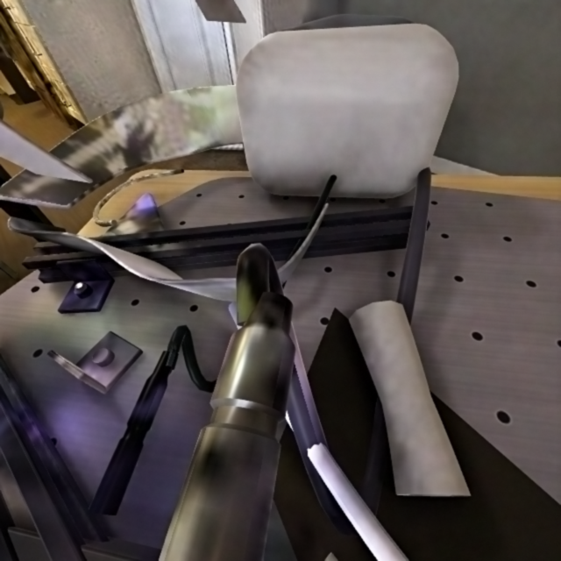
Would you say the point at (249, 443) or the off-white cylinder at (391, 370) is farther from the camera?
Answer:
The off-white cylinder at (391, 370)
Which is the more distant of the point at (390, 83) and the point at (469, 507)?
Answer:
The point at (390, 83)
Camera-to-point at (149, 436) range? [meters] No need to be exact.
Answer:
0.13 m
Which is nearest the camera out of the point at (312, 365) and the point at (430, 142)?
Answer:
The point at (312, 365)
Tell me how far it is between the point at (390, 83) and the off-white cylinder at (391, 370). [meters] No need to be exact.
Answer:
0.15 m
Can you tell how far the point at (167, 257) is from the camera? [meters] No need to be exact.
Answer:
0.18 m
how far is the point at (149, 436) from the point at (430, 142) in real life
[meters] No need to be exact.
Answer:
0.23 m
